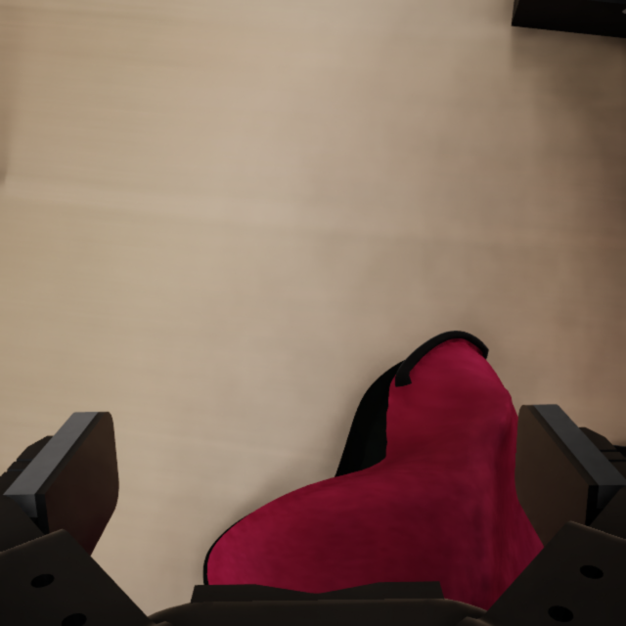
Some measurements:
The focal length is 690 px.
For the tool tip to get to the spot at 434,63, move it 5.7 centimetres to the right, 9.8 centimetres up and 20.6 centimetres forward.
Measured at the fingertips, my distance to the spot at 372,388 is 12.5 centimetres.
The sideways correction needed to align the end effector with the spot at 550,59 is 11.1 centimetres to the right.
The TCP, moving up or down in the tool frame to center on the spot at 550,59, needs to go 9.9 centimetres up.
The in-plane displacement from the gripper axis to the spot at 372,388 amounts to 2.3 centimetres to the right and 3.3 centimetres down.
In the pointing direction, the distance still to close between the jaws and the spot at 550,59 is 20.3 centimetres.
